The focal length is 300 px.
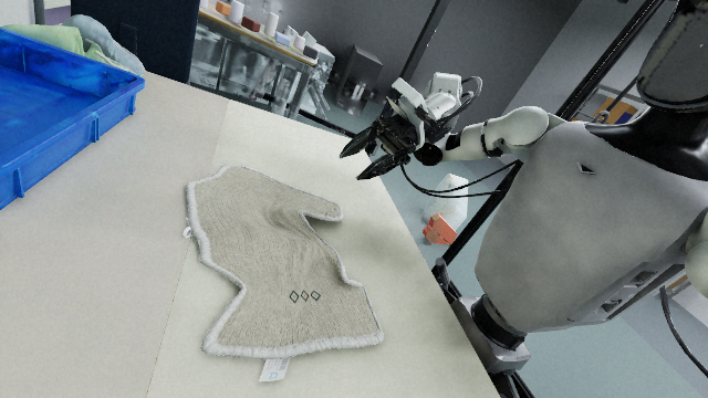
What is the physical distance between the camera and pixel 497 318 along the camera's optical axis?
0.496 metres

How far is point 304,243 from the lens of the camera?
429 millimetres

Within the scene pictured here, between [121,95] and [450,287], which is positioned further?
[450,287]

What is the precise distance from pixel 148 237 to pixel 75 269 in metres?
0.074

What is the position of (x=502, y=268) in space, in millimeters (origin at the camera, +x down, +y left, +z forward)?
(108, -232, 462)

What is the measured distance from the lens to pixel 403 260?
543mm

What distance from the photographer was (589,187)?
13.88 inches

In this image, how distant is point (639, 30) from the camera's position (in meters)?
1.026

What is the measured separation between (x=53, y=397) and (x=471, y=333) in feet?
1.730

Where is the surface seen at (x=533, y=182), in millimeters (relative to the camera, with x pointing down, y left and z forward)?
(-23, -253, 417)

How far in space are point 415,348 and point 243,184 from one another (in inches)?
14.75

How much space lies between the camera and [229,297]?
0.342 metres

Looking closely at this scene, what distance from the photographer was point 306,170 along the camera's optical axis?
2.180ft

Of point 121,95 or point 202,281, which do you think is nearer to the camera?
point 202,281

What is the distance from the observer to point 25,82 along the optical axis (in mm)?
496

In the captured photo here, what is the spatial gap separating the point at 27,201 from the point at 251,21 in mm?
1898
